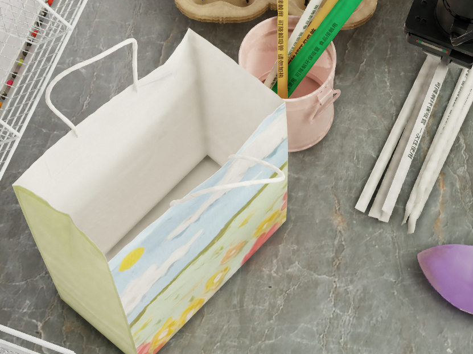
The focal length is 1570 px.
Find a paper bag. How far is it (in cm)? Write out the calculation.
Location: (196, 121)
Opposite edges: (49, 272), (247, 70)
Span in pixels = sqrt((247 - 49)^2 + (272 - 70)^2) = 283 px
Actual span: about 26.1 cm
Distance = focal length * actual span / span in pixels = 1570 * 26.1 / 283 = 144.8 cm
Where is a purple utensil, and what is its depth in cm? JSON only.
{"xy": [458, 278], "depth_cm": 154.8}
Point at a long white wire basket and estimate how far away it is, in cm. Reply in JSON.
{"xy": [5, 140], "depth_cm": 128.1}
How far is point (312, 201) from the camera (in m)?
1.59
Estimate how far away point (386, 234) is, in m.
1.58
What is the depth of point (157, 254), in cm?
134.2
